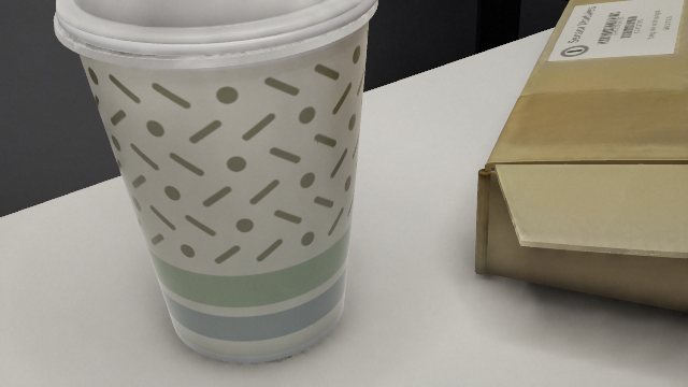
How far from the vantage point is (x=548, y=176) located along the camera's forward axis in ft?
0.901

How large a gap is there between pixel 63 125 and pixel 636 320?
1.271 meters

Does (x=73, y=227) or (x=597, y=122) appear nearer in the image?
(x=597, y=122)

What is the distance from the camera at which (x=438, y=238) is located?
33.1 cm

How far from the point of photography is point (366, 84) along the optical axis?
1.798 m

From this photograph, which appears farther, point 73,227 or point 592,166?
point 73,227

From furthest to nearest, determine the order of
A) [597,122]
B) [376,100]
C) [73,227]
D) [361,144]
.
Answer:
[376,100]
[361,144]
[73,227]
[597,122]

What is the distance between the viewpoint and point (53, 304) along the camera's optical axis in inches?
11.93

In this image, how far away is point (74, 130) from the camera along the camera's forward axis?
4.681 ft

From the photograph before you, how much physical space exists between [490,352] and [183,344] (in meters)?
0.102

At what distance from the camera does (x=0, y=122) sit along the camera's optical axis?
4.405 ft

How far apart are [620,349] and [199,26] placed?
16.9 cm

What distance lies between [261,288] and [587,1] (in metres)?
0.254

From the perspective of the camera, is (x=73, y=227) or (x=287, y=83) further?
(x=73, y=227)

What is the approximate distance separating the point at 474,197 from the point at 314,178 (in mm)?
135

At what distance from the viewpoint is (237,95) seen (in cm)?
21.2

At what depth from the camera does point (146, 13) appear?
0.675 feet

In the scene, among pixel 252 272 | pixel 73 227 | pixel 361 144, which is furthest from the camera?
pixel 361 144

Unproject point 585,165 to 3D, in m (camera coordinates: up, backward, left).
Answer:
(0.009, -0.273, -0.078)

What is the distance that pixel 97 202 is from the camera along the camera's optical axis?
0.364m

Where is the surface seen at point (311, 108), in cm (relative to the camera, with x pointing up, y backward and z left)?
(2.3, -22.4, 0.9)

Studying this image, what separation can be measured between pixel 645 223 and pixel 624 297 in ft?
0.162

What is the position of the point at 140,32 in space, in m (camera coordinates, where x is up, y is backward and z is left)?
(0.039, -0.205, 0.049)
